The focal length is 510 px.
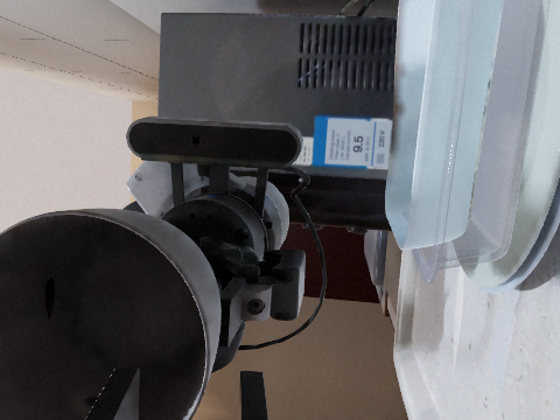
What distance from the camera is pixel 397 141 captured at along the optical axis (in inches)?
17.82

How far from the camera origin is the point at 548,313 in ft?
1.022

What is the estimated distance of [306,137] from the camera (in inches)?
29.25

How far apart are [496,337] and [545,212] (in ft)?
0.536

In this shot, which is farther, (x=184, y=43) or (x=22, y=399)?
(x=184, y=43)

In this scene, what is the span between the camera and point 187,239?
204mm

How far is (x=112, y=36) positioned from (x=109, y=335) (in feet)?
3.946

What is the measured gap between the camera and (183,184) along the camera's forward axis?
0.396 metres

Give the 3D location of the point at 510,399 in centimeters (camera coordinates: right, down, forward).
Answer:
(15.7, 13.0, 36.0)

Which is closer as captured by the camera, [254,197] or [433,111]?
[433,111]

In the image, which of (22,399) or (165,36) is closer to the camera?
(22,399)

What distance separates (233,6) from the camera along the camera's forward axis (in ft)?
3.110

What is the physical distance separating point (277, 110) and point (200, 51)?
0.143 metres

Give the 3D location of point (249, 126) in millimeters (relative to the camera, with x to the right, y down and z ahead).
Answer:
(-21, -56, 344)

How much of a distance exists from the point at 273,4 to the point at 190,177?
63.7 cm

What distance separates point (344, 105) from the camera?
0.733m

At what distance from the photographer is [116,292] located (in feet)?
0.761
